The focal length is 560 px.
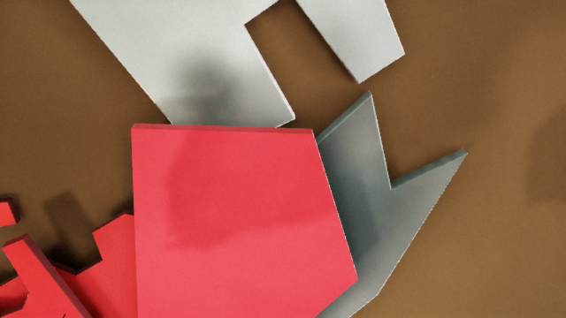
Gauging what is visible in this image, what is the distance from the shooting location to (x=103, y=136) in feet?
0.377

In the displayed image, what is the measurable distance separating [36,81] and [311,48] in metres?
0.054

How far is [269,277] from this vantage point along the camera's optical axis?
11.8cm

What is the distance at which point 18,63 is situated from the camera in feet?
0.356

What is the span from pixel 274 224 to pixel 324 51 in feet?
0.118

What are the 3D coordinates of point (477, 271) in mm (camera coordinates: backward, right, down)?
(-133, 46, 27)

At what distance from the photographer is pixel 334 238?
0.115 metres

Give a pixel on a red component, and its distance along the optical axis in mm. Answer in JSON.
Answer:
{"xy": [227, 252], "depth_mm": 116}

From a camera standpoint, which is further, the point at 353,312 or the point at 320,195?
the point at 353,312

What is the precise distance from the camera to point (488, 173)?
0.123 m

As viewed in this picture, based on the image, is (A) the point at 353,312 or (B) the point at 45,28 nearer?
(B) the point at 45,28

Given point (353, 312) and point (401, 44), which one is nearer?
point (401, 44)

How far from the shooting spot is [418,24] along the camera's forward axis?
0.110 meters

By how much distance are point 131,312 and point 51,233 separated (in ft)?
0.081

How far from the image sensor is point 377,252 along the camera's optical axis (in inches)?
4.95

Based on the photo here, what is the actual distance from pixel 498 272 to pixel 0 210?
4.43 inches

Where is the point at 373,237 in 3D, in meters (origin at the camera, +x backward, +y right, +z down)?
(-0.124, 0.020, 0.017)

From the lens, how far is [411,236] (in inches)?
4.91
